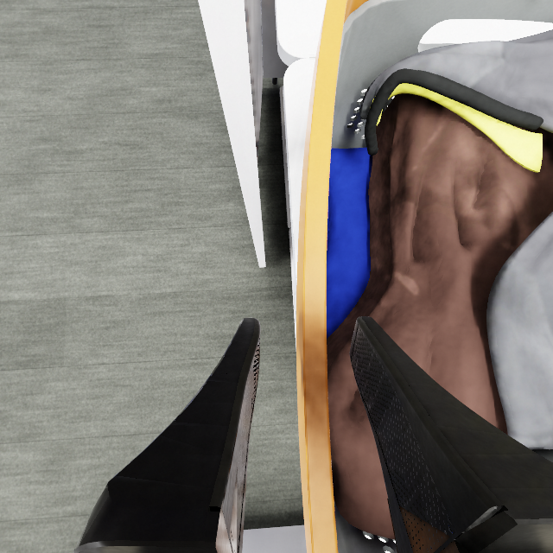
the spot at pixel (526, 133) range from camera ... 8.0 inches
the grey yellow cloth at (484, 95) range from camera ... 7.4 inches
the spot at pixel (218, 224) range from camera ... 42.7 inches
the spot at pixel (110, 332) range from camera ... 40.3 inches
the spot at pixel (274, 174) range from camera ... 44.0 inches
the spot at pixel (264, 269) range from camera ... 42.0 inches
